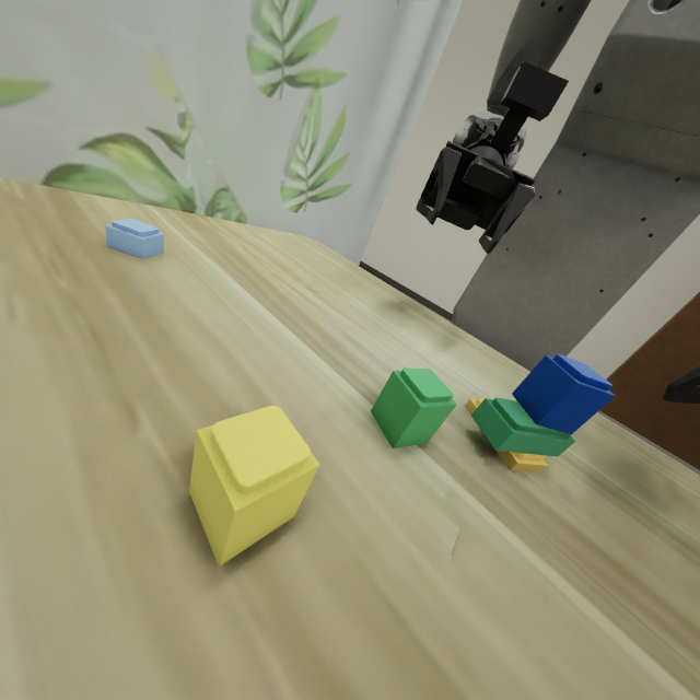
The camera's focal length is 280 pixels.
How far does the spot at (x=202, y=448) lie from the point of view of this shot?
A) 3.6 inches
B) 2.5 inches
Answer: A
Estimate how far from the lens the green square brick at pixel (x=426, y=407) is.
A) 13.1 inches
B) 27.6 inches
C) 6.2 inches
D) 2.9 inches
Answer: C
How far does the spot at (x=517, y=395) lie from the point of view of this shot?
A) 12.1 inches
B) 8.2 inches
C) 5.5 inches
Answer: B
